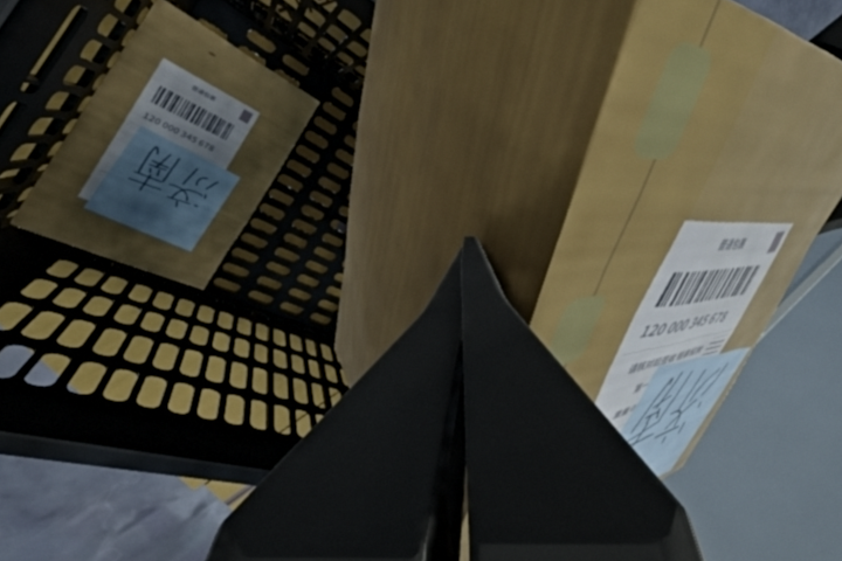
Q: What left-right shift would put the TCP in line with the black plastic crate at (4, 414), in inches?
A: 10.2 inches to the left
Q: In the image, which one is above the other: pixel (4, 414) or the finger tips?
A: The finger tips
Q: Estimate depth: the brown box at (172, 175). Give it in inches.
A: About 13.4 inches
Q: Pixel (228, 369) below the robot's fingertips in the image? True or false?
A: True
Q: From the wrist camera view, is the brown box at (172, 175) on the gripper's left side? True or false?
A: True
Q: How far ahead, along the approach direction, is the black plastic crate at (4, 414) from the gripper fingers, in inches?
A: About 1.2 inches
